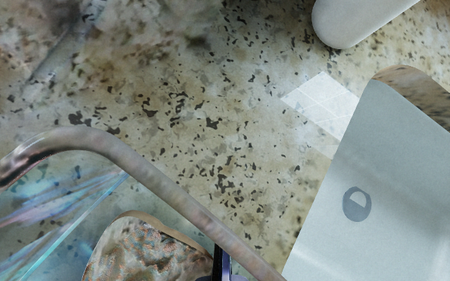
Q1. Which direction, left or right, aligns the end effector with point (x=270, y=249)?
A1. right

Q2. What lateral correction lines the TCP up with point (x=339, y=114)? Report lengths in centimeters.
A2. right: 13.6 cm

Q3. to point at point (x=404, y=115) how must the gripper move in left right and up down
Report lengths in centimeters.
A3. right: 33.9 cm and up: 13.6 cm

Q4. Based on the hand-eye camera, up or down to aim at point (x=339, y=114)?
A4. up

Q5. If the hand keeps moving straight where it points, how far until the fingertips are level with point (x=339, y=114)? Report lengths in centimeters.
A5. 4.6 cm

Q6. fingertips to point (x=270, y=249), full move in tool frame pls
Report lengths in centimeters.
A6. right: 4.8 cm, down: 1.4 cm and forward: 1.8 cm

